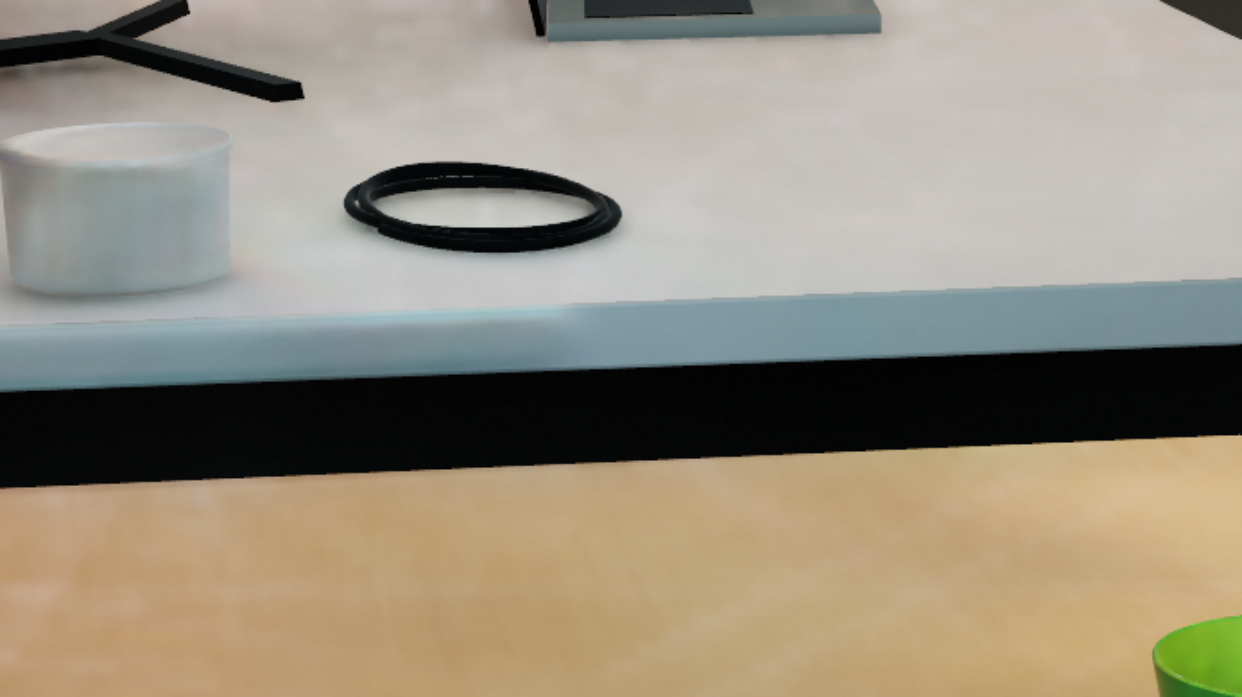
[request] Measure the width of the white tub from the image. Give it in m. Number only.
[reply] 0.11
